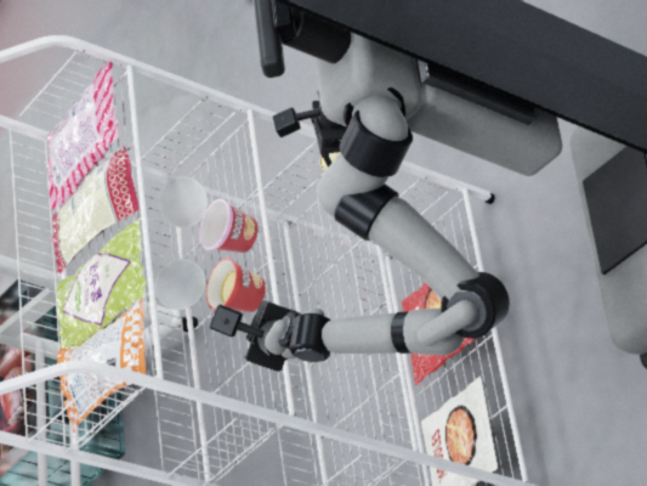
- Depth estimate for the green snack bag near <107, 282>, please. Use m.
= 3.72
- From the camera's point of view, how much farther is the red container near <253, 289> than the spot at pixel <359, 126> in m?
= 0.60
- What's the camera's distance to the pink snack bag near <77, 130> in m?
= 3.91
- Can you tell me whether the spot at pixel <569, 78> or the white wire rack near <217, 96> is closer to the camera?
= spot at pixel <569, 78>
- which one is more distant the spot at pixel <227, 248> or the spot at pixel <233, 338>
= spot at pixel <233, 338>
- distance from camera to the spot at pixel <609, 315> in m?
= 3.74
- Give an estimate of the distance between the pink snack bag near <77, 130> and the white wire rack near <217, 96>. Use m.
= 0.29
